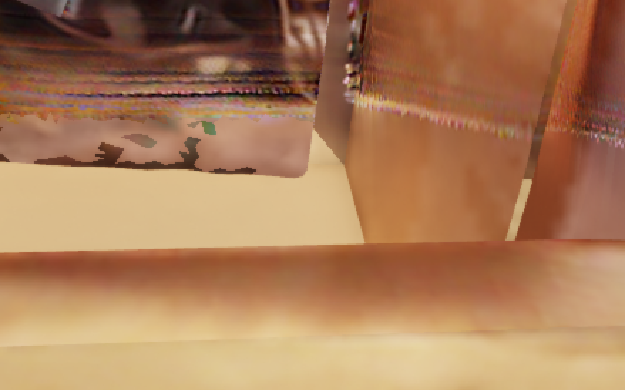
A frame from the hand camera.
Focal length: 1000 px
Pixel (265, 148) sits 0.410 m from the camera.
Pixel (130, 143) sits 0.399 m from the camera.
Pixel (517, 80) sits 0.293 m from the camera.
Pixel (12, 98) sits 0.382 m from the camera.
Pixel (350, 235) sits 0.482 m from the camera.
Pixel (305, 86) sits 0.386 m from the camera.
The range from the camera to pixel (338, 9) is 0.497 m.
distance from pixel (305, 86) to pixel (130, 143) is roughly 0.074 m
